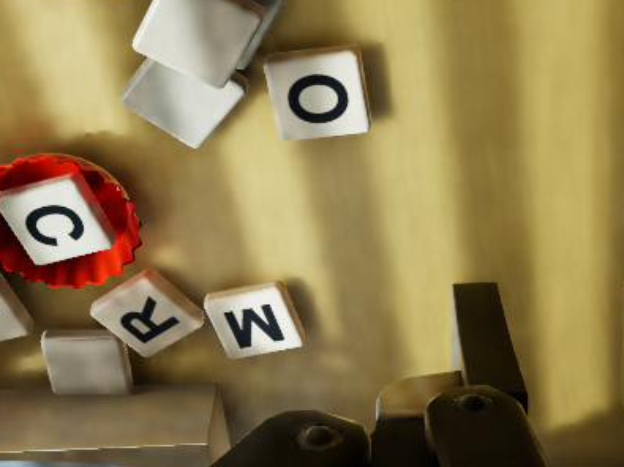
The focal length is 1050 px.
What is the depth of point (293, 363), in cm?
25.4
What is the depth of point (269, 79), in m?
0.203
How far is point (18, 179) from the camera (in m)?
0.218
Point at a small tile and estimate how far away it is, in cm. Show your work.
Location: (256, 310)
Edges: (215, 327), (295, 311)
Size in pixels = sqrt((295 - 215)^2 + (327 - 311)^2) = 82 px
Physical size ≈ 1.9 cm
Distance = focal length * physical size / size in pixels = 1050 * 1.9 / 82 = 24.3 cm
